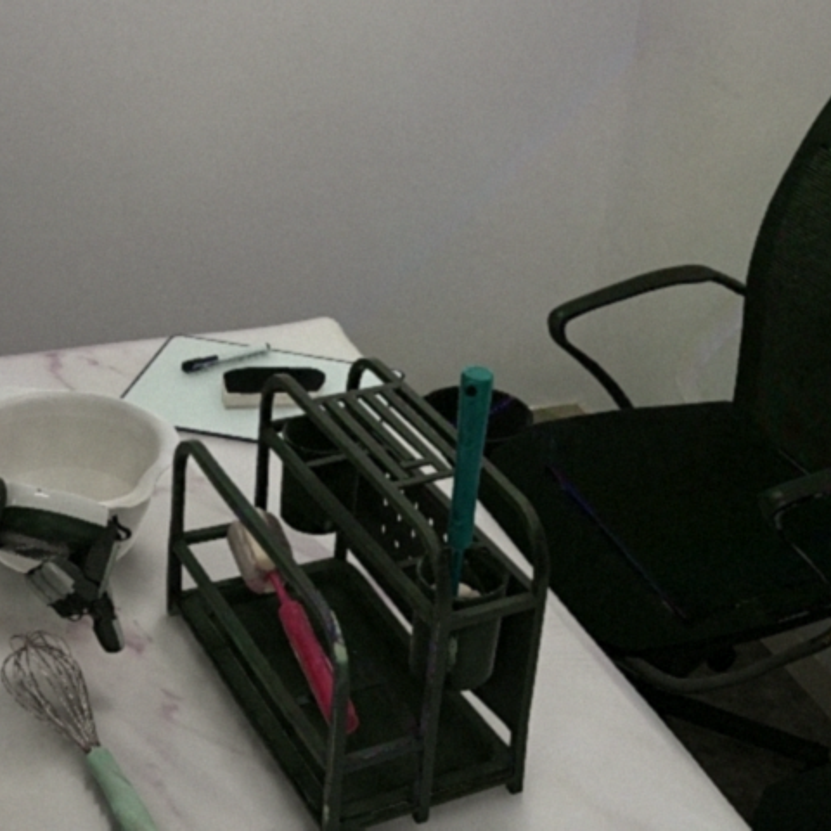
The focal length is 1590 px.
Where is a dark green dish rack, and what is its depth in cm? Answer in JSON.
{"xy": [244, 636], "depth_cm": 133.5}
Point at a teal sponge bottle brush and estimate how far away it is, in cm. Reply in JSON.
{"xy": [461, 515], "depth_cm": 120.5}
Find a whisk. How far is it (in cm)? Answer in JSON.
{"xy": [120, 800], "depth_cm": 123.7}
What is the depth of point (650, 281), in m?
2.373
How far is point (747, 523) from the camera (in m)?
2.235
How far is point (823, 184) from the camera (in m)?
2.275
